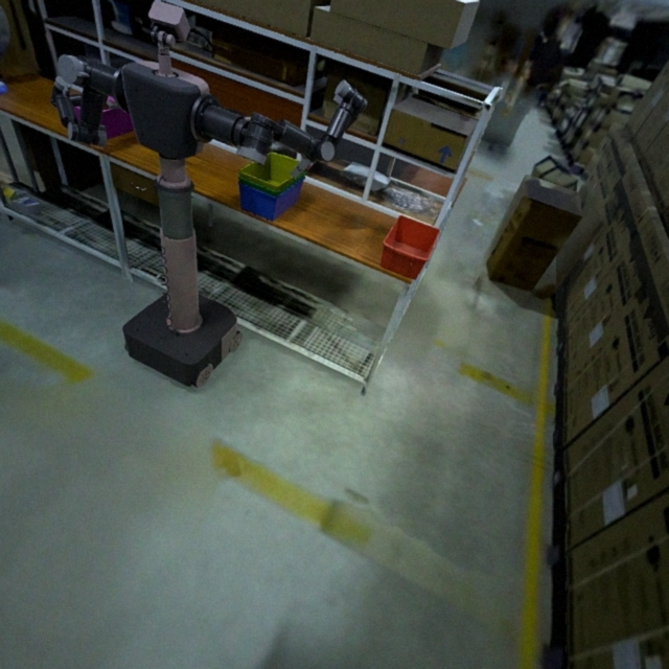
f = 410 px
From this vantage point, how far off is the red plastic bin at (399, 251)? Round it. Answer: 1.8 m.
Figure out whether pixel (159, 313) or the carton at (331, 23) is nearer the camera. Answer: The carton at (331, 23).
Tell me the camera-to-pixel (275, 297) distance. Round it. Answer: 2.9 m.
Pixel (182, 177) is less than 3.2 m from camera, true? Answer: Yes.
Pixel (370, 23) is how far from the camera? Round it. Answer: 1.9 m.
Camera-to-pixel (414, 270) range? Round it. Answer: 1.9 m.
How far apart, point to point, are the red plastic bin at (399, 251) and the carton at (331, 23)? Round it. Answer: 1.1 m.
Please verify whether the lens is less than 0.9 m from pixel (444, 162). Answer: No.
